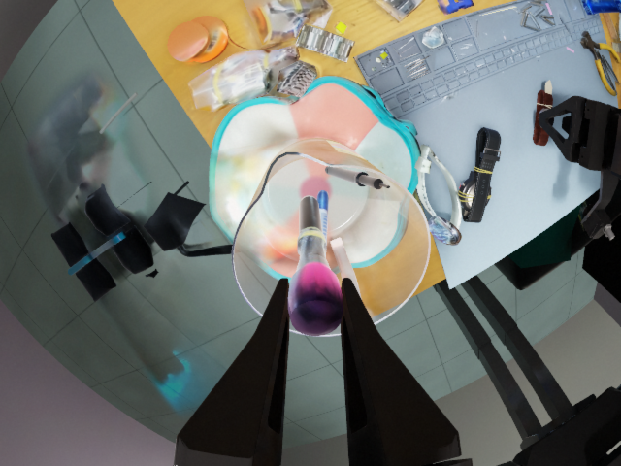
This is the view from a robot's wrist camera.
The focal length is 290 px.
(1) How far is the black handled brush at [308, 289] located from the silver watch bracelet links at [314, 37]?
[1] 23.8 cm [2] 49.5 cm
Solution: [1]
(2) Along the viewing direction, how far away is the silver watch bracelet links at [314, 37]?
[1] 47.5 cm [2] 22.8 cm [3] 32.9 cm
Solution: [2]
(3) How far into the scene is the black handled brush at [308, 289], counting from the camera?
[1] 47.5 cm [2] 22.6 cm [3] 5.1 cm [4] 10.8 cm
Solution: [4]
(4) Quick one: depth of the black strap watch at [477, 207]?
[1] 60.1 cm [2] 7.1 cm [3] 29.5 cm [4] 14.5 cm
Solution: [3]
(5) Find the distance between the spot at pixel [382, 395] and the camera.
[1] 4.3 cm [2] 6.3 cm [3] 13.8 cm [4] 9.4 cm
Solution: [2]
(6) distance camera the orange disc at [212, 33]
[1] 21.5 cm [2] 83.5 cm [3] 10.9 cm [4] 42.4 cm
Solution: [1]
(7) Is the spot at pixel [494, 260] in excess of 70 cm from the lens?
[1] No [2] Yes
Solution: [1]
